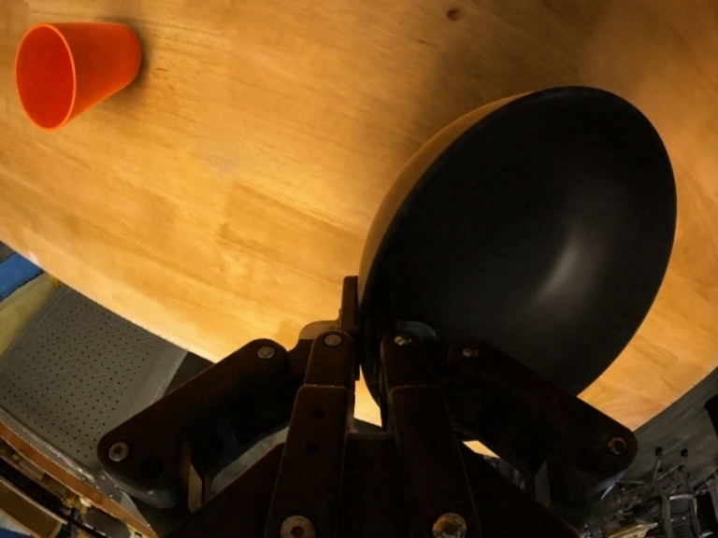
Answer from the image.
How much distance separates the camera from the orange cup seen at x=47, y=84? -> Around 18.2 centimeters
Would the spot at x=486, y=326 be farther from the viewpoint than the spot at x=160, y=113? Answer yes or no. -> No
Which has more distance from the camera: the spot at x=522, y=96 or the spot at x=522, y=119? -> The spot at x=522, y=119
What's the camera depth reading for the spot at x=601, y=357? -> Around 17.9 centimeters
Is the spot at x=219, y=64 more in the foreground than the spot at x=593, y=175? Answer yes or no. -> No
